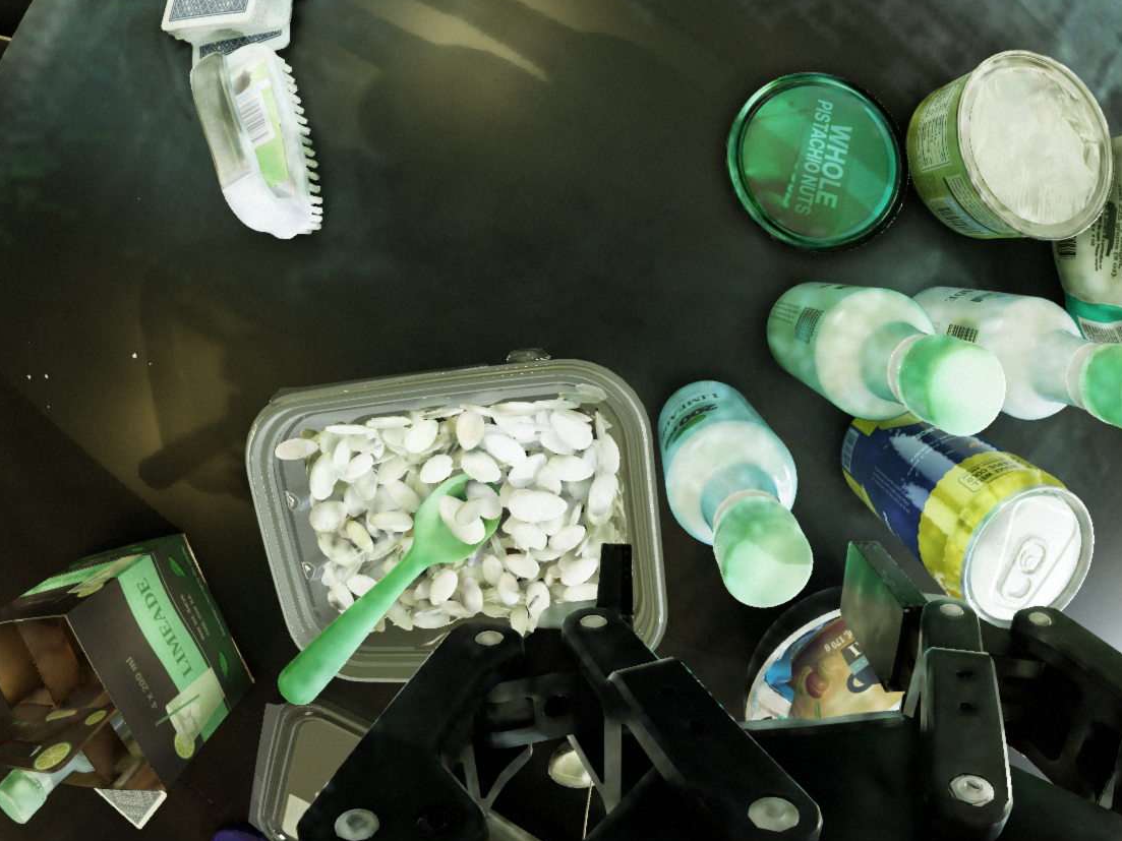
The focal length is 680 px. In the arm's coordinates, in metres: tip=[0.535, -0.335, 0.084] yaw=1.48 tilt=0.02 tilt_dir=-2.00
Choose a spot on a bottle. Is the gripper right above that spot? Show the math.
Bottle: at (708, 434)
Going straight down, the gripper lands at: (735, 563)
Gap right in the image ~ -0.002 m
Gap up in the image ~ 0.018 m
Image right, in the arm's axes = (cos(yaw), sin(yaw)) = (cos(1.48), sin(1.48)) = (0.091, 0.996)
Image up, in the arm's axes = (-sin(yaw), cos(yaw)) = (-0.996, 0.091)
Move = gap right * image right + gap up * image up = -0.002 * (0.091, 0.996) + 0.018 * (-0.996, 0.091) = (-0.018, 0.000) m
Goal = tip + move = (0.535, -0.335) + (-0.018, 0.000) = (0.517, -0.335) m
Length of the move = sqrt((-0.018)**2 + 0.000**2) = 0.018 m
Lined up (within 0.02 m)? 0.018 < 0.02, so yes
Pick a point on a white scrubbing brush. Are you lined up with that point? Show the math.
White scrubbing brush: at (248, 159)
Going straight down, the gripper lands at: (735, 563)
Gap right in the image ~ -0.190 m
Gap up in the image ~ 0.131 m
Image right, in the arm's axes = (cos(yaw), sin(yaw)) = (cos(1.48), sin(1.48)) = (0.091, 0.996)
Image up, in the arm's axes = (-sin(yaw), cos(yaw)) = (-0.996, 0.091)
Move = gap right * image right + gap up * image up = -0.190 * (0.091, 0.996) + 0.131 * (-0.996, 0.091) = (-0.148, -0.177) m
Goal = tip + move = (0.535, -0.335) + (-0.148, -0.177) = (0.387, -0.512) m
Length of the move = sqrt((-0.148)**2 + (-0.177)**2) = 0.231 m
Lined up (within 0.02 m)? 0.231 >= 0.02, so no
